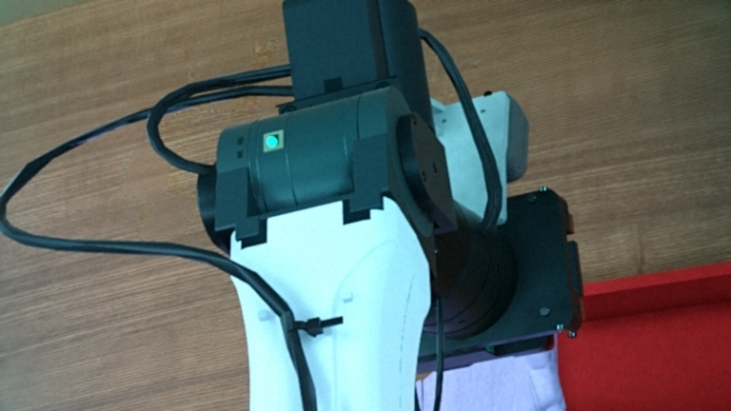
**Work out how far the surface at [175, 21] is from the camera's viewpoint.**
It's about 133.4 centimeters away.

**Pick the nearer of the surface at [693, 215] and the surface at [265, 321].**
The surface at [265, 321] is closer to the camera.

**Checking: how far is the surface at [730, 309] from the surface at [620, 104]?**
Best guess: 16.7 centimeters.

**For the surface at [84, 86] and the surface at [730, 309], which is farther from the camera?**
The surface at [84, 86] is farther.

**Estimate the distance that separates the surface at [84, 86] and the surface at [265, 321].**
Close to 73.4 centimeters.

